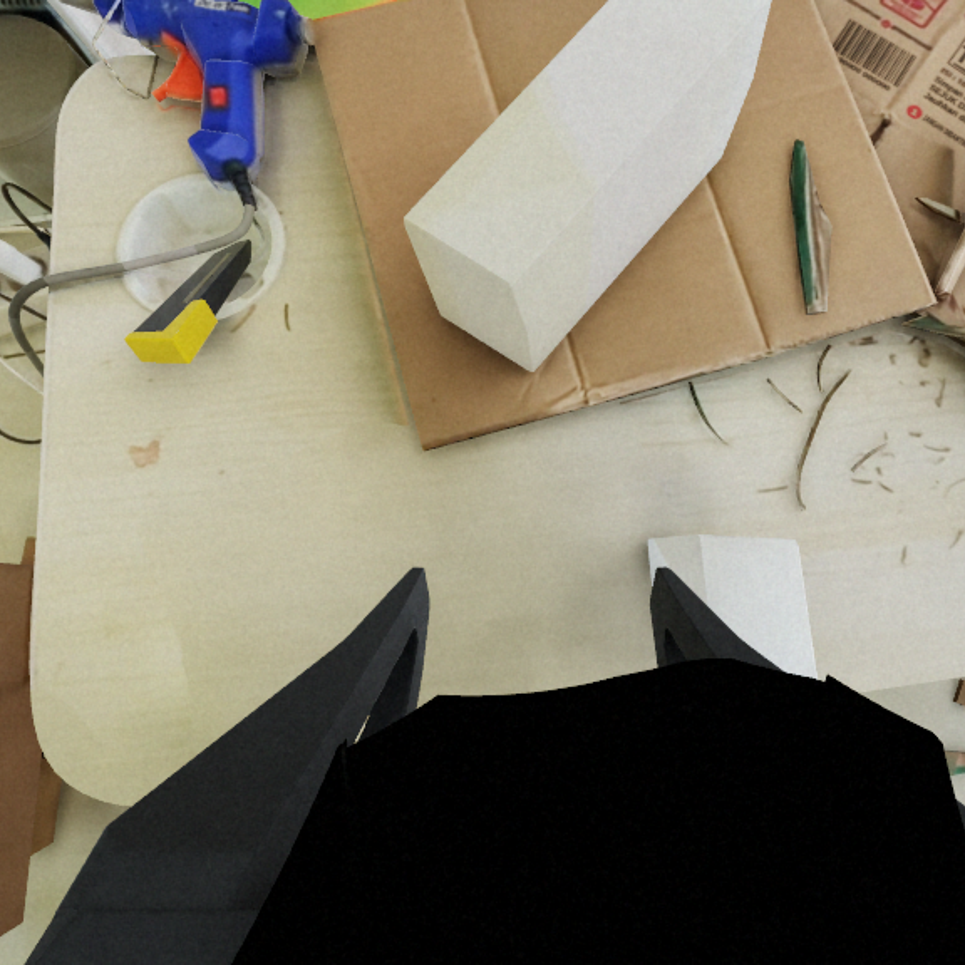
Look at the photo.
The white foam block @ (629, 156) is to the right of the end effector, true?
Yes
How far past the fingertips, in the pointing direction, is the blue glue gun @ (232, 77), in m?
0.228 m
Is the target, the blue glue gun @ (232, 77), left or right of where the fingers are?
Left
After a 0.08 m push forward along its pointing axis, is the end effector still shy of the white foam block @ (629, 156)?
Yes
